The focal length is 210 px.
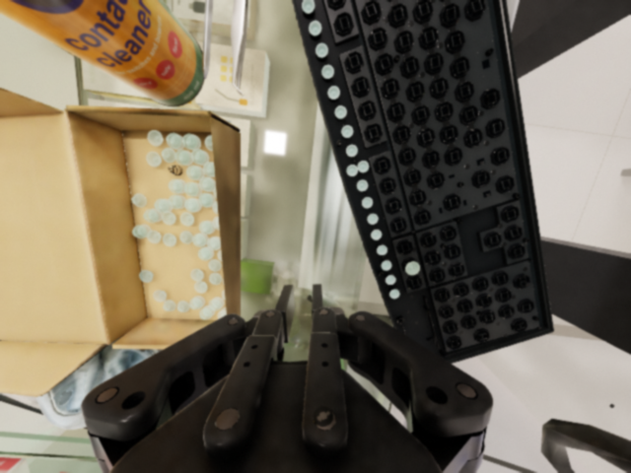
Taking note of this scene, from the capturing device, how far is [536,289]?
0.211m

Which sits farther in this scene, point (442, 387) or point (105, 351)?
point (105, 351)

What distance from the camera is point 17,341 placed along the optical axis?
0.189 m

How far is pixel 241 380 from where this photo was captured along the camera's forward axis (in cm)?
6.7

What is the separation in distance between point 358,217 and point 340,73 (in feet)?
0.400

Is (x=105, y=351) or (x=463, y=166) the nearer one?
(x=463, y=166)

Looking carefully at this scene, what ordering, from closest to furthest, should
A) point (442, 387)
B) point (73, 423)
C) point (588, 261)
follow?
1. point (442, 387)
2. point (73, 423)
3. point (588, 261)

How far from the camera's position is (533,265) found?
0.206 metres

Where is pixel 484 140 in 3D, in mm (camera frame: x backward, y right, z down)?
(-181, 146, -83)

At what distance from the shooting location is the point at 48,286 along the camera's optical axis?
179mm

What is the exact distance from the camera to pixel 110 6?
0.347 ft

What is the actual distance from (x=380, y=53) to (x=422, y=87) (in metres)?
0.044

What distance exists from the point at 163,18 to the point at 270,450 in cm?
22.6

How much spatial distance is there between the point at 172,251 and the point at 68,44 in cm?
15.7

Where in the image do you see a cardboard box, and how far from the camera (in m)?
(49, 260), 0.175 m

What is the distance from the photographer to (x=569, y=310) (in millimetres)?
372

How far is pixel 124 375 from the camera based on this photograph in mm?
75

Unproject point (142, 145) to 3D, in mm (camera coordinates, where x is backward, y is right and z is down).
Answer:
(-194, -160, -84)

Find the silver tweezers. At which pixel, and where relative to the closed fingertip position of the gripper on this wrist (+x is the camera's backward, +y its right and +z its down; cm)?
[241,9], offset (-0.9, -5.0, -22.6)
